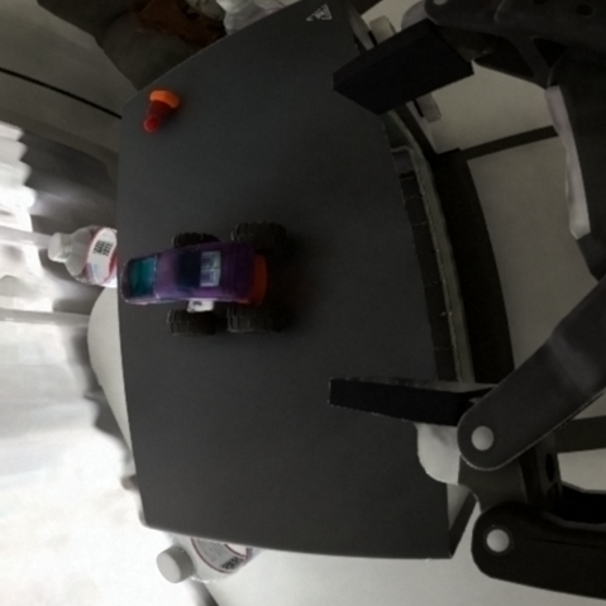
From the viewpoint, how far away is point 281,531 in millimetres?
174

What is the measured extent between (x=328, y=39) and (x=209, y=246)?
15.4 centimetres

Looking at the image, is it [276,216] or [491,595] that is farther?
[491,595]

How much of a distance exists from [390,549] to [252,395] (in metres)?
0.104

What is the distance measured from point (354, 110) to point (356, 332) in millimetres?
116

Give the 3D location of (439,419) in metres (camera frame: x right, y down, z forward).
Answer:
(0.027, 0.022, 0.069)

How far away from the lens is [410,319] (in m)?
0.162

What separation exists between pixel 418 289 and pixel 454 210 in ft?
0.664

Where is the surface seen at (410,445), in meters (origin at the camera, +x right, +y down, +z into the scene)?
(0.047, 0.061, 0.154)

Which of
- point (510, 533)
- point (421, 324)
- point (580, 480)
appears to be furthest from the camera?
point (580, 480)

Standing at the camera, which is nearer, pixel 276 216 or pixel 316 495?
pixel 316 495

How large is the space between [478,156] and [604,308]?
330 mm

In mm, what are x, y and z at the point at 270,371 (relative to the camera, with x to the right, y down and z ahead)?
(-16, 34, 188)

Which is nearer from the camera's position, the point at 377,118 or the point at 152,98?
the point at 377,118

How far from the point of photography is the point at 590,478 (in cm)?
26.0

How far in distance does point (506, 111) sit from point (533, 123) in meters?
0.031

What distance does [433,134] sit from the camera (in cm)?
37.3

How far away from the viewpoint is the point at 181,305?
0.721 ft

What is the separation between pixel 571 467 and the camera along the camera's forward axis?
0.890 ft

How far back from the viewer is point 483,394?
2.87 inches

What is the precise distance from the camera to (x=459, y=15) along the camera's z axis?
0.220 feet

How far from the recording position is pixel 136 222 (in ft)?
0.820

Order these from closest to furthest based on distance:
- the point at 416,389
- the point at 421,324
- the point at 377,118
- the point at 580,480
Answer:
the point at 416,389, the point at 421,324, the point at 377,118, the point at 580,480
